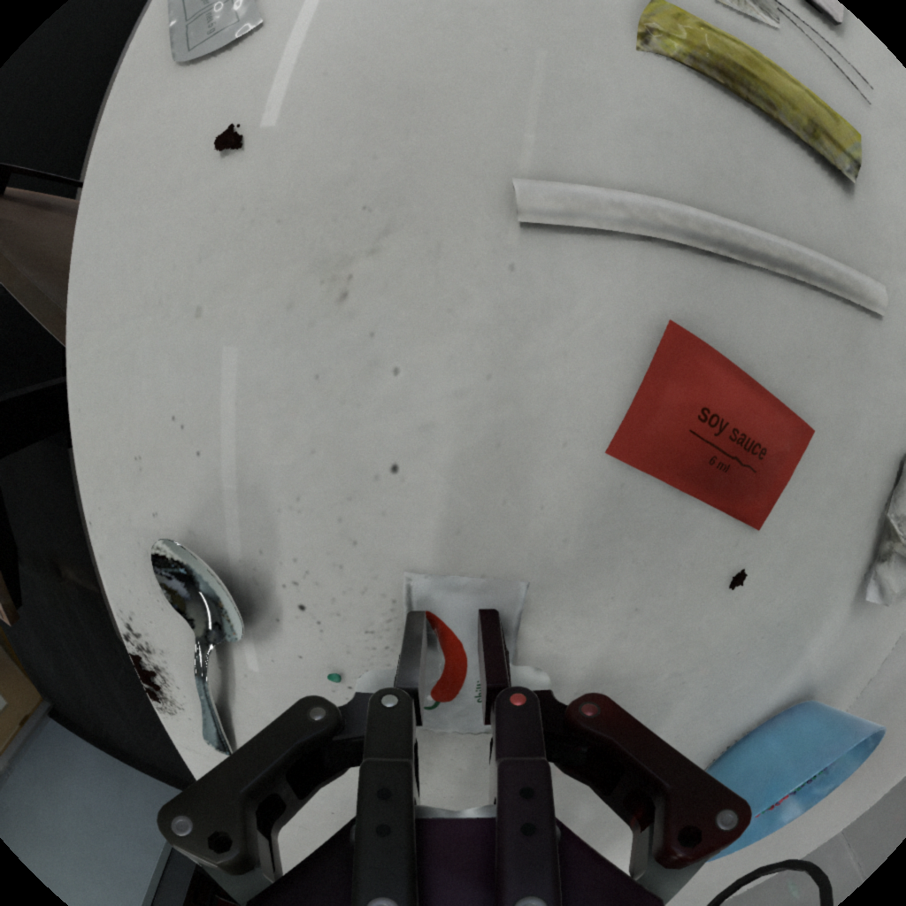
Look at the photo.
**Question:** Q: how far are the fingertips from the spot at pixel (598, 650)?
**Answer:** approx. 2.5 in

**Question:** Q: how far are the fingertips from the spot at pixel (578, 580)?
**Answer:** approx. 1.9 in

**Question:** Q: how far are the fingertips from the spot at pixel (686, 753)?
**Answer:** approx. 8.4 in

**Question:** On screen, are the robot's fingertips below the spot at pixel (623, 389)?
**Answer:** yes

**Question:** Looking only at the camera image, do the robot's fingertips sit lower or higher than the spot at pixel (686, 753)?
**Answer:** higher

